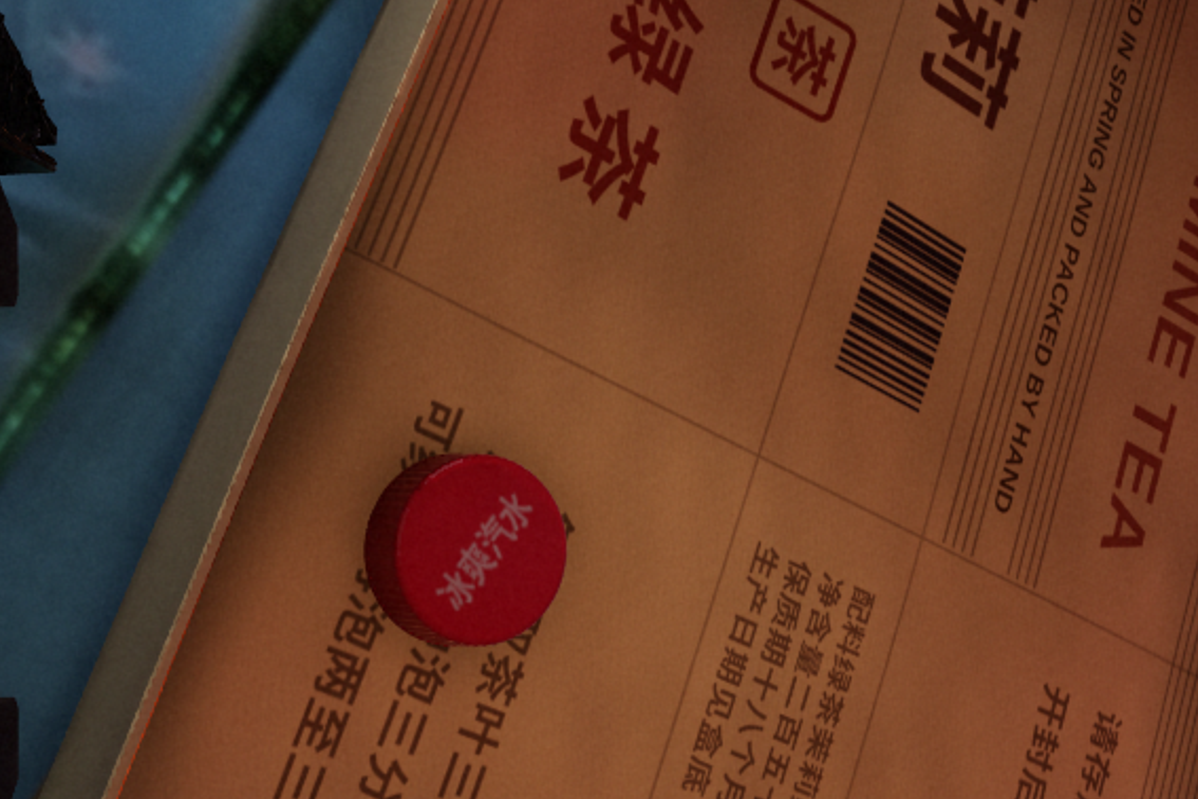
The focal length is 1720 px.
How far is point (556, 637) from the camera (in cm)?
28.8
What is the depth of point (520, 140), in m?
0.294
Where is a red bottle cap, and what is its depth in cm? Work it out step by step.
Pixel: (461, 512)
Edge pixels: (363, 549), (566, 549)
Size in pixels = 566 - 363 = 203 px
True size: about 3.2 cm
Distance = focal length * true size / size in pixels = 1720 * 3.2 / 203 = 27.1 cm
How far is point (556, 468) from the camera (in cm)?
29.1
